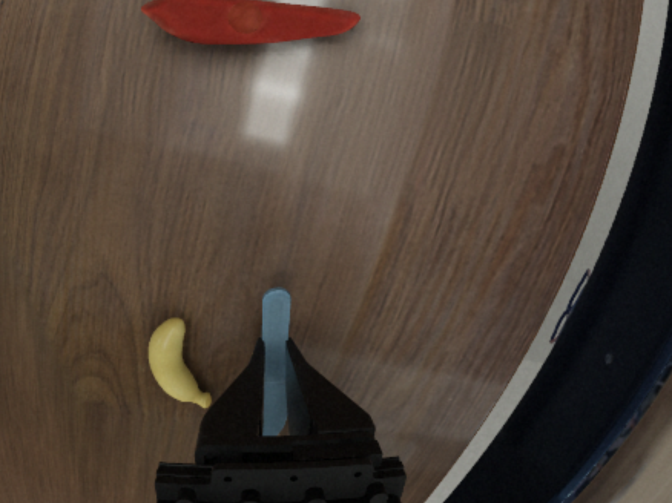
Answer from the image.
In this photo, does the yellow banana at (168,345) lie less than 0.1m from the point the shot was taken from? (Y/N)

N

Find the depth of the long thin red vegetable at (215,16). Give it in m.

0.166

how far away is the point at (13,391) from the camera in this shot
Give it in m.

0.248

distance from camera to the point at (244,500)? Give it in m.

0.112

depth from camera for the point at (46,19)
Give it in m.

0.166

